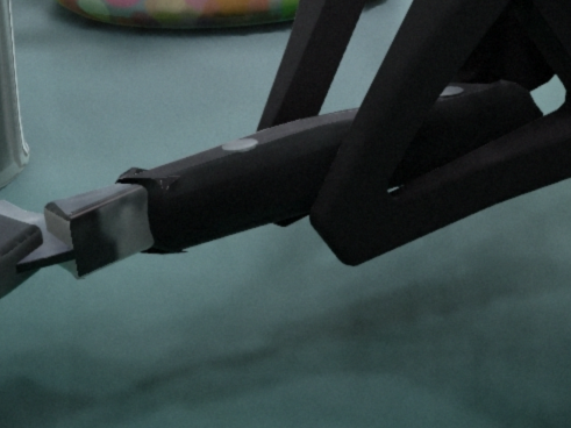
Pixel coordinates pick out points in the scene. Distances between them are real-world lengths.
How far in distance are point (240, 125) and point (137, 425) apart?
205mm

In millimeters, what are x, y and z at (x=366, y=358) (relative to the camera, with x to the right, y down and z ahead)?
(16, 28, 516)

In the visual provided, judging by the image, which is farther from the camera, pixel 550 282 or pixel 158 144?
pixel 158 144

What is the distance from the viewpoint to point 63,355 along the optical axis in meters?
0.528

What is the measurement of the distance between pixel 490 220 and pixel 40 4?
0.915 ft

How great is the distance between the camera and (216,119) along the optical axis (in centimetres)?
69.1

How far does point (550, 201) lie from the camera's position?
605 millimetres

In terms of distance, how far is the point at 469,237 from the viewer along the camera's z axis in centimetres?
58.4

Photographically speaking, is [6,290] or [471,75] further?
[471,75]

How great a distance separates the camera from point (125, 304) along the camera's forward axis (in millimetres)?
556

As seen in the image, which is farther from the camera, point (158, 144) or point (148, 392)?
point (158, 144)

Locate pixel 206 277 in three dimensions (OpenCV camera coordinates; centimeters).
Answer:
(-1.7, 1.4, 56.9)

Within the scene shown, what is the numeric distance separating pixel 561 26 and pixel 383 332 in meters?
0.071

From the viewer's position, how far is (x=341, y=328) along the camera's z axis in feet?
1.750

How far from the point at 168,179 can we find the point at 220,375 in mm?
41

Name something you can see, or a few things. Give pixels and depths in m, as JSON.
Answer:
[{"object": "knife", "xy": [162, 200], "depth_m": 0.498}]

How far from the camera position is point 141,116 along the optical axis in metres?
0.698

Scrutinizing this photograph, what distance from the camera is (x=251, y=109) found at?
0.698 metres
